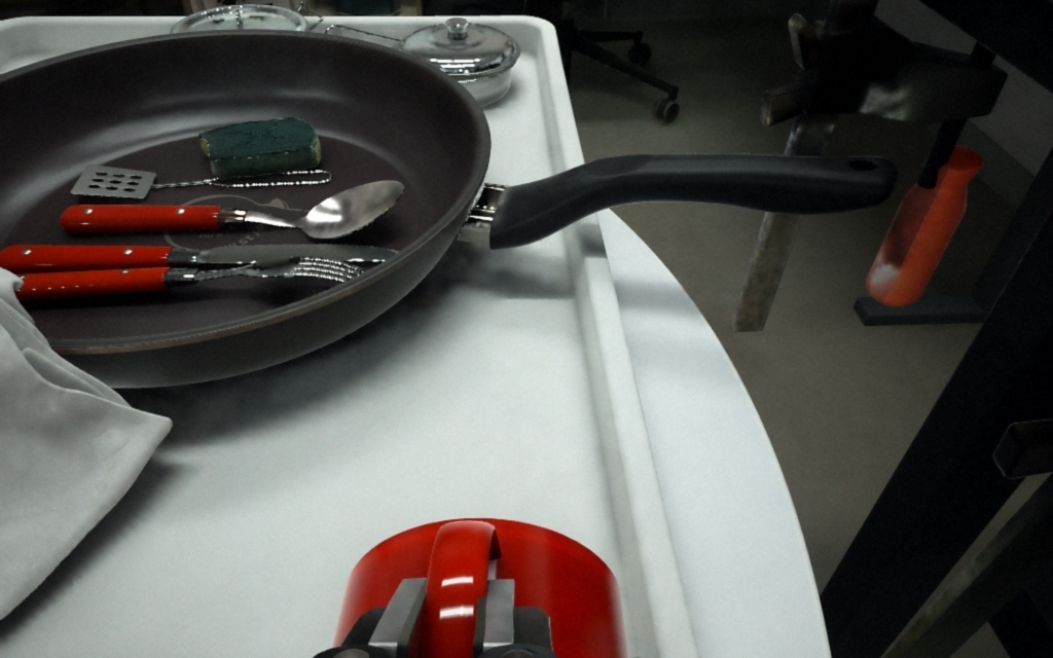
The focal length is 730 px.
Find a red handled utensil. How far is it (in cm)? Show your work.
Pixel: (377, 200)
Edges: (72, 232), (391, 207)
Span in the image = √((391 − 72)² + (232 − 207)²) = 320 px
Physical span ≈ 17.8 cm
Distance = focal length × physical span / span in the image = 730 × 17.8 / 320 = 40.6 cm
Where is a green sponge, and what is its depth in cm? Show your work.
Pixel: (275, 149)
Edges: (205, 154), (319, 141)
Span in the image = √((319 − 205)² + (154 − 141)²) = 115 px
Physical span ≈ 6.7 cm
Distance = focal length × physical span / span in the image = 730 × 6.7 / 115 = 42.5 cm
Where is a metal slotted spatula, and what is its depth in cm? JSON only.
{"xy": [144, 184], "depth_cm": 44.3}
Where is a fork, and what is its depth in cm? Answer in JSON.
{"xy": [115, 286], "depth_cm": 35.8}
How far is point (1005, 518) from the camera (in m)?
1.155
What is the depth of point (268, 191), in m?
0.445
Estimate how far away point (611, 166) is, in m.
0.348
